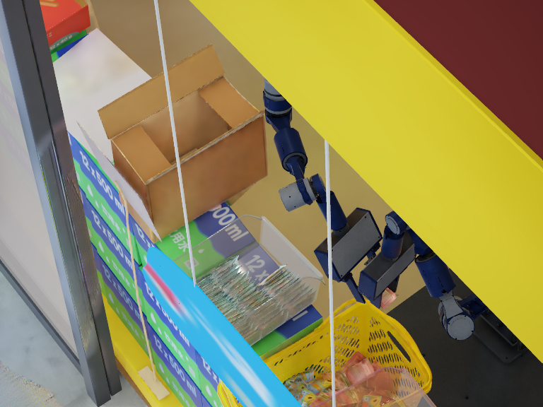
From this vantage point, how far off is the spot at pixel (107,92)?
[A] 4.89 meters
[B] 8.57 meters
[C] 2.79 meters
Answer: A
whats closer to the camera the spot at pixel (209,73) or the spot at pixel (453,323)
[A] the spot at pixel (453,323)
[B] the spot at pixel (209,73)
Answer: A
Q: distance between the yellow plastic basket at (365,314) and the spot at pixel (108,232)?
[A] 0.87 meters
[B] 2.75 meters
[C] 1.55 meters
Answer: A
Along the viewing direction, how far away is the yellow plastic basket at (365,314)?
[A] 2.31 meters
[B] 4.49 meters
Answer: B
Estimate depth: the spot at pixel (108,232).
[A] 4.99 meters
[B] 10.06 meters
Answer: A
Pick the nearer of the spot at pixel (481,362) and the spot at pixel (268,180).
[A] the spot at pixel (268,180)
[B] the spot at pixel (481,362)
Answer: B
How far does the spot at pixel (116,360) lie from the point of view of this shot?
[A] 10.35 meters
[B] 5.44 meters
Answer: B
